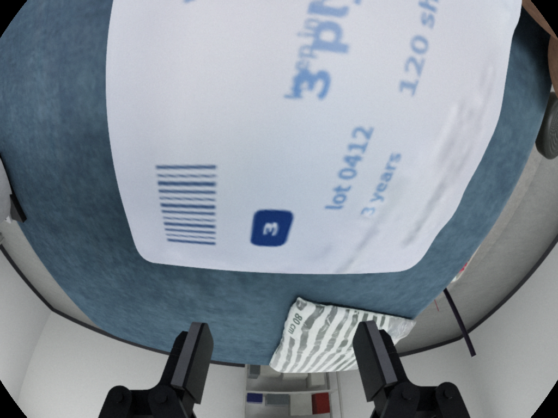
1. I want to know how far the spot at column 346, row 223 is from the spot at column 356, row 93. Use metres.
0.039 m
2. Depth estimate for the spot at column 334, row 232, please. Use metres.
0.071 m
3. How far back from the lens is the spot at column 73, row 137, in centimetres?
12.9 cm
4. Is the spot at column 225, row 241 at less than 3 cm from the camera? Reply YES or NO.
NO
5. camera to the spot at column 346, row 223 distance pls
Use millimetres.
69 mm
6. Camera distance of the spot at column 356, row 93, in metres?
0.045 m
